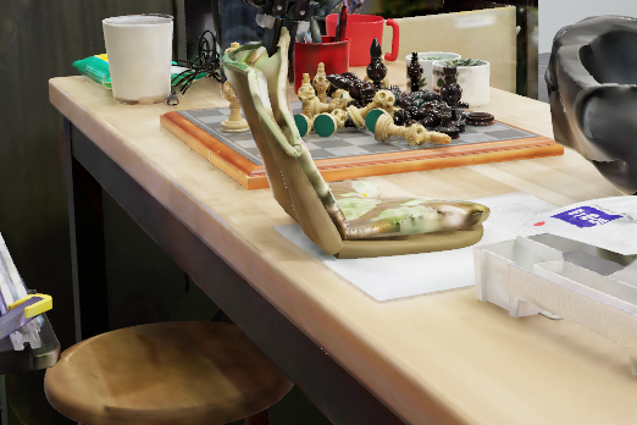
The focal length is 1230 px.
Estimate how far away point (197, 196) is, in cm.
127.5
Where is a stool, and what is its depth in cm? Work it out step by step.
Position in the image: (155, 402)
Edges: (50, 403), (274, 403)
Span in the image = 274 − 50 = 224 px
Physical span ≈ 27.8 cm
Depth = focal length × physical span / span in the image = 1230 × 27.8 / 224 = 152.7 cm
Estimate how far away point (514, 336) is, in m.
0.866
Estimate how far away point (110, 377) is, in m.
1.569
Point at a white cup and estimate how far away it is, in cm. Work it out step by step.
Position in the image: (128, 58)
Edges: (136, 104), (137, 24)
Span in the image = √((137 − 136)² + (104 − 24)²) = 80 px
Physical span ≈ 11.8 cm
Depth = focal length × physical span / span in the image = 1230 × 11.8 / 80 = 181.4 cm
